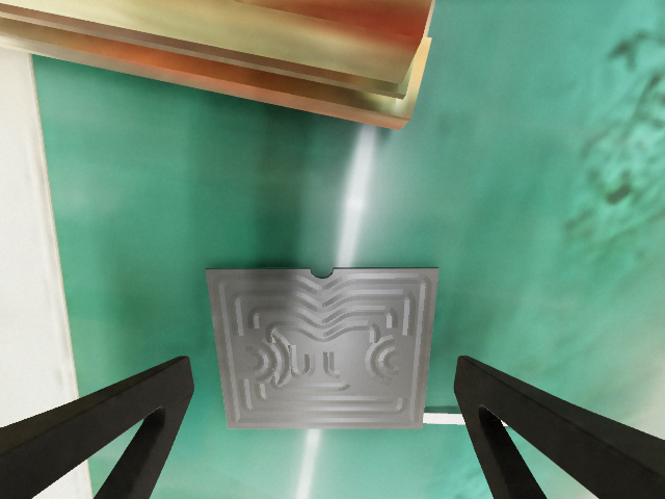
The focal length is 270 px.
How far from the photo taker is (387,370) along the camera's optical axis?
10.1cm

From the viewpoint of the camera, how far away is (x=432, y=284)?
92mm

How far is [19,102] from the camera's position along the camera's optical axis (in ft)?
0.256

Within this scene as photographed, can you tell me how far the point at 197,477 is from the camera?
0.122 m

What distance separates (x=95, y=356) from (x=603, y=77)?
19.5cm

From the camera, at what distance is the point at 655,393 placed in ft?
0.352

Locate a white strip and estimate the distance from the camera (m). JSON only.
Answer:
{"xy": [440, 417], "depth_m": 0.108}

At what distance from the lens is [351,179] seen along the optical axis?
8.5 cm

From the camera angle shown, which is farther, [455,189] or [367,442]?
[367,442]

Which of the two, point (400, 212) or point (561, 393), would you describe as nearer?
point (400, 212)

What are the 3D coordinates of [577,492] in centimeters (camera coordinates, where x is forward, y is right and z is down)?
(12.3, 11.3, 11.2)

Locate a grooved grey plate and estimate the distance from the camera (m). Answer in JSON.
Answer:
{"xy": [341, 336], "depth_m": 0.097}

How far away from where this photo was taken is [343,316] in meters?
0.095

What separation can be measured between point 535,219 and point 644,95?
0.143 feet

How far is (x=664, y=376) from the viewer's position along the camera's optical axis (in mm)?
105

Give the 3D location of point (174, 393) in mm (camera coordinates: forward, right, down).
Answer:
(78, -47, 42)

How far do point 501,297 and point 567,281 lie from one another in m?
0.023

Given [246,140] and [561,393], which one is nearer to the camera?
[246,140]

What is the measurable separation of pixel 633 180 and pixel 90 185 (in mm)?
173
